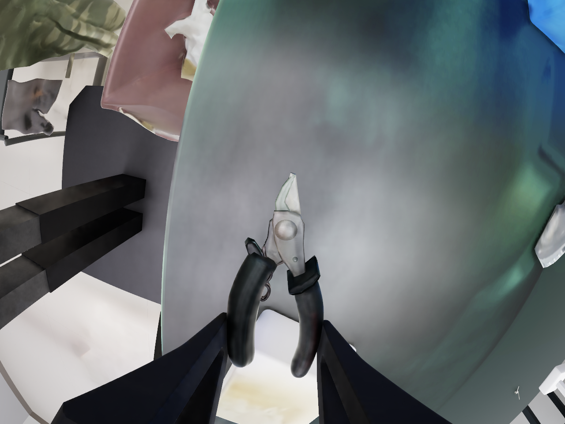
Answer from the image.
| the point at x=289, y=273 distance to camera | 9.5 cm. |
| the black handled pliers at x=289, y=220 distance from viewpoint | 8.4 cm. |
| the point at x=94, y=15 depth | 41.6 cm. |
